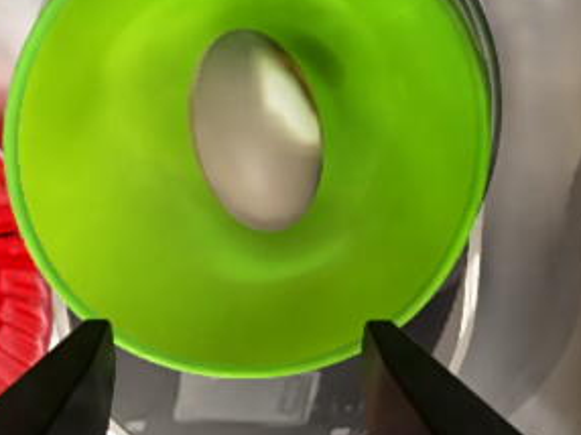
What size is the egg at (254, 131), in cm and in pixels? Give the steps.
True span ~ 5.2 cm
Edge pixels: (254, 30), (254, 229)
Apparent span = 229 - 30 = 199 px
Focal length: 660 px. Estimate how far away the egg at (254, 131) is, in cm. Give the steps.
Depth = focal length * true span / apparent span = 660 * 5.2 / 199 = 17.2 cm
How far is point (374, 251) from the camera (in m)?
0.189
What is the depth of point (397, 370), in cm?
9.1
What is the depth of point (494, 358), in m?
0.278
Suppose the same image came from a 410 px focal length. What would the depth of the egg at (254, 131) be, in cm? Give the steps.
Depth = focal length * true span / apparent span = 410 * 5.2 / 199 = 10.7 cm
